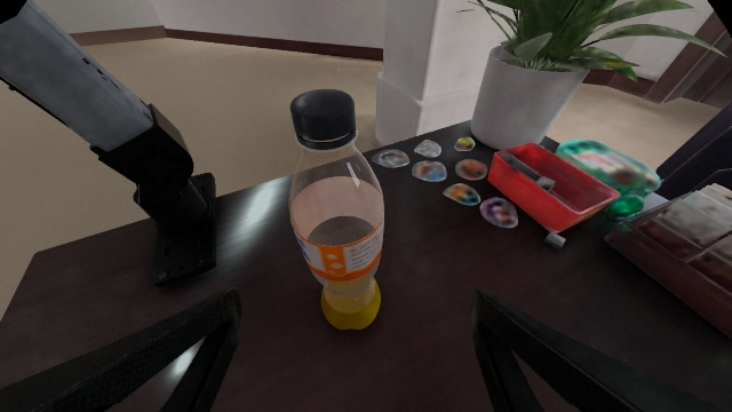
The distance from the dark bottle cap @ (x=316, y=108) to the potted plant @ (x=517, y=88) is 42 centimetres.
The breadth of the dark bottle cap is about 3 centimetres.
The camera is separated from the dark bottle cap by 10 centimetres.
